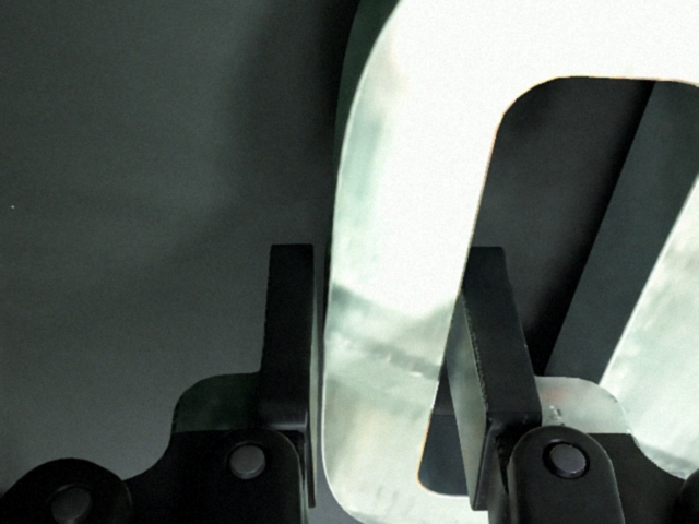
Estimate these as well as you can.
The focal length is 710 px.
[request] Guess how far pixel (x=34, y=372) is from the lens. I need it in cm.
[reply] About 17.8 cm.
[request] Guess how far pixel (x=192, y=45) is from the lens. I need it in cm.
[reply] Pixel (x=192, y=45) sits about 11.9 cm away.
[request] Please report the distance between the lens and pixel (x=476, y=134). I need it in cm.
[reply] Depth: 9.0 cm.
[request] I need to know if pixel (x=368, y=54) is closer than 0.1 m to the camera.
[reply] yes
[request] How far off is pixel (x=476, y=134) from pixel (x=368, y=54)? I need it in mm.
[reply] About 17 mm.
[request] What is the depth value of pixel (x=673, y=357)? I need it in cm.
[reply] Depth: 11.9 cm.
